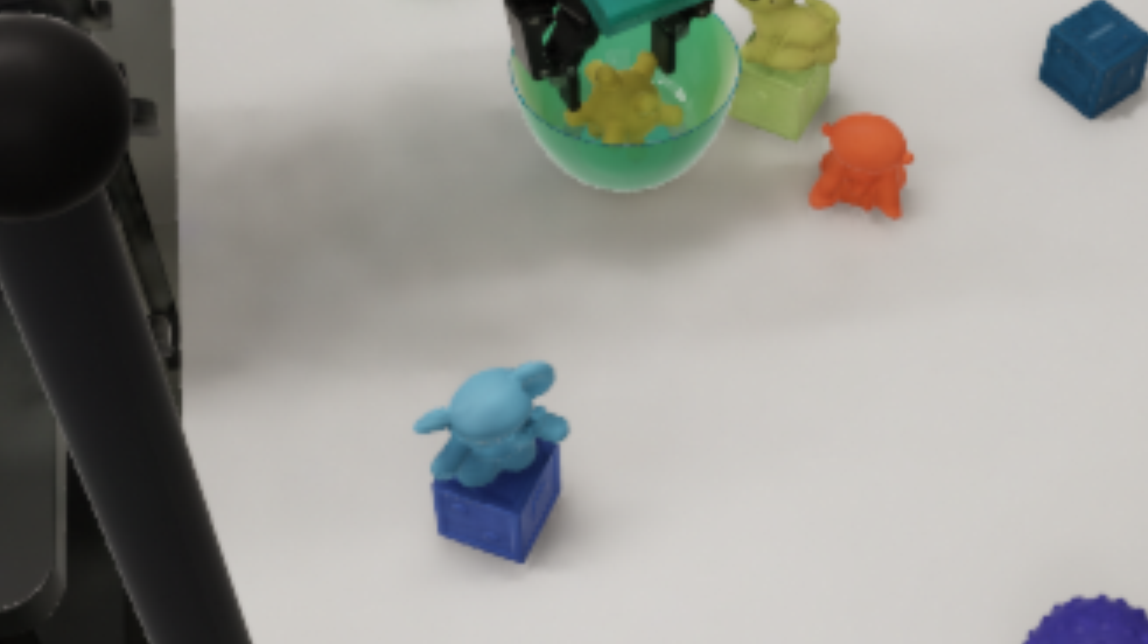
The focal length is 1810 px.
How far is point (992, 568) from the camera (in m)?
1.048
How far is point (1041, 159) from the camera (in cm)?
127.0
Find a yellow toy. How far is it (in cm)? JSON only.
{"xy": [810, 40], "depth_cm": 121.9}
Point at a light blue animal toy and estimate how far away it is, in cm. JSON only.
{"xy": [512, 428], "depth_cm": 94.7}
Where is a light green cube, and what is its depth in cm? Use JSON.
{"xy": [775, 92], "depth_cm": 123.7}
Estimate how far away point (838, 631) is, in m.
1.013
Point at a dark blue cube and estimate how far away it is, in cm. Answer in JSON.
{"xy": [1107, 57], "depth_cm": 126.9}
